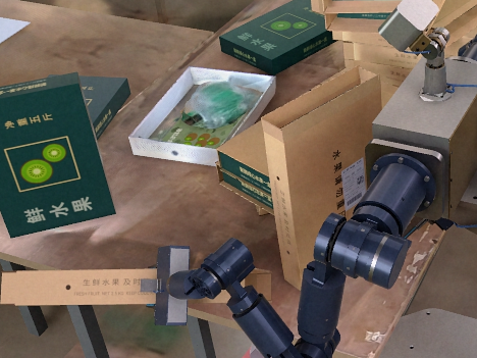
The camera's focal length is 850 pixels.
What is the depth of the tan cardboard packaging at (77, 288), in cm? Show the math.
True size ≈ 7.3 cm
Edge pixels: (77, 270), (78, 304)
Apparent size = √((78 − 77)² + (304 − 270)²) = 34 px
Depth = focal length × true size ÷ apparent size = 850 × 7.3 ÷ 34 = 182.5 cm
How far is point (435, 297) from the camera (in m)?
3.148
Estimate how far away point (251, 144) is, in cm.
232.0
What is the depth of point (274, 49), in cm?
307.6
